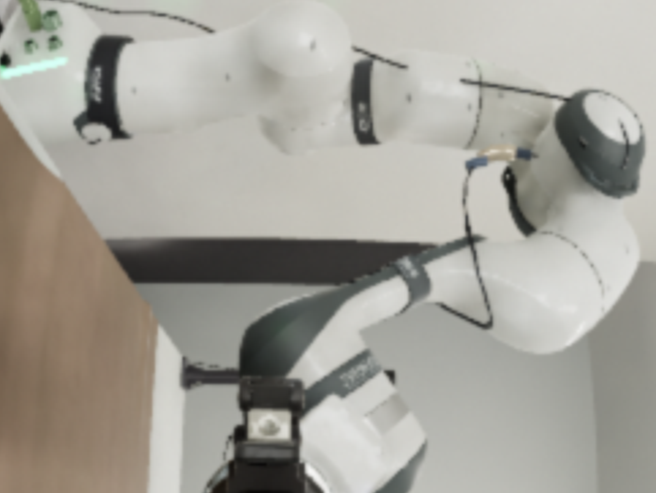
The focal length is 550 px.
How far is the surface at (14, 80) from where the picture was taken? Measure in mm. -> About 514 mm
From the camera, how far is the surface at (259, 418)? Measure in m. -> About 0.197 m
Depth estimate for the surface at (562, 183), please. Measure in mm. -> About 542 mm
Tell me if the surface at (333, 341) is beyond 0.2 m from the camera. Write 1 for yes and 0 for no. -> 1
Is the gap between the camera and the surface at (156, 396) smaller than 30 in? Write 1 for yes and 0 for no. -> 0
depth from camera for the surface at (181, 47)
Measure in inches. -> About 21.7 in
